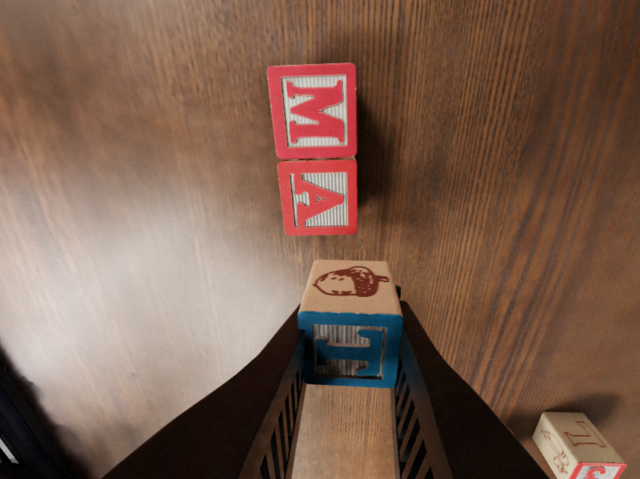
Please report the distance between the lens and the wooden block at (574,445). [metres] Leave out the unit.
0.154
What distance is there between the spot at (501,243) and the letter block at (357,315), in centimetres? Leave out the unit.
10.6
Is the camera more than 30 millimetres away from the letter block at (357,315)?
yep
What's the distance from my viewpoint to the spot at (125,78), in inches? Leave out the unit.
4.6
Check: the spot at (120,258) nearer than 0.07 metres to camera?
nope
